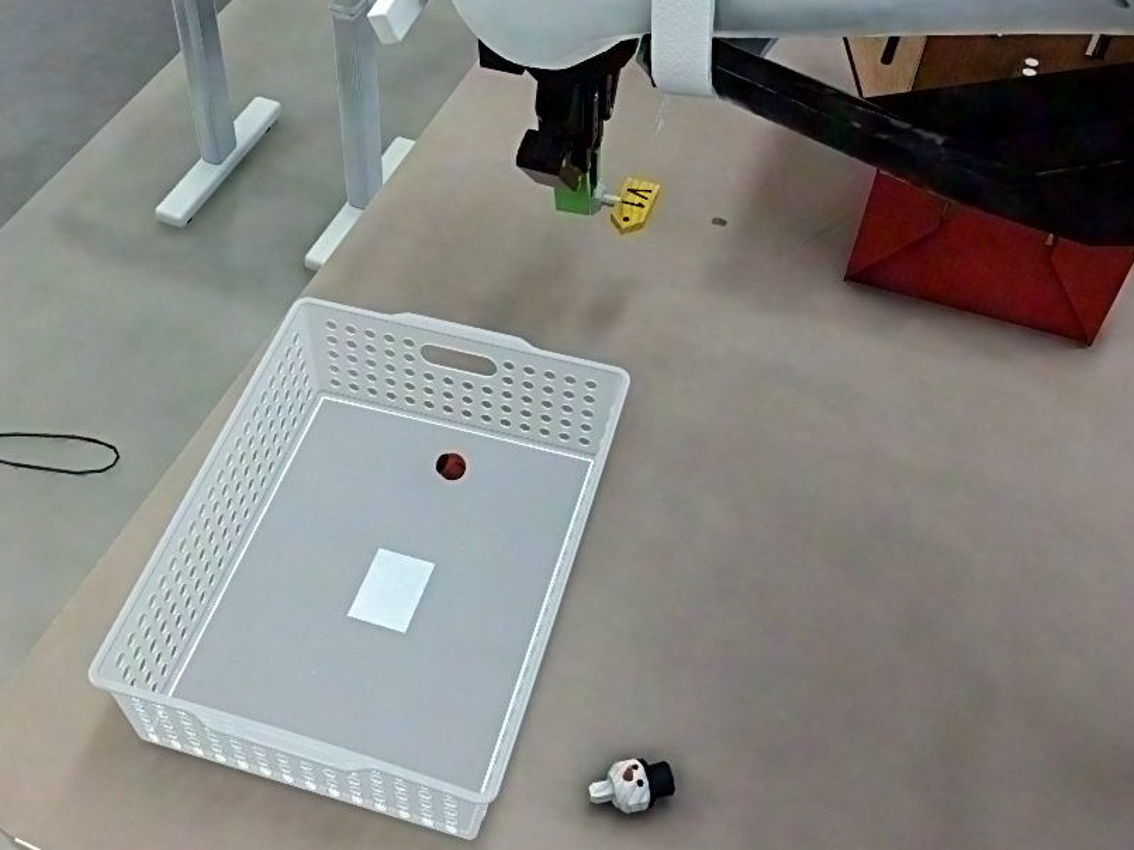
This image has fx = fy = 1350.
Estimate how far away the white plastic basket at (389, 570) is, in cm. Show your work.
True size: about 28.8 cm
Opposite edges: (278, 781), (426, 316)
Size in pixels = sqrt((426 - 278)^2 + (781 - 316)^2) = 488 px
Distance = focal length * true size / size in pixels = 1350 * 28.8 / 488 = 79.7 cm
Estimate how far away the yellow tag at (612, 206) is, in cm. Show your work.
True size: about 3.9 cm
Opposite edges: (590, 206), (652, 206)
Size in pixels = 652 - 590 = 62 px
Distance = focal length * true size / size in pixels = 1350 * 3.9 / 62 = 84.9 cm
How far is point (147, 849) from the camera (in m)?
0.692
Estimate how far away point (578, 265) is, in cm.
95.9
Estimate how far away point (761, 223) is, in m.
0.985
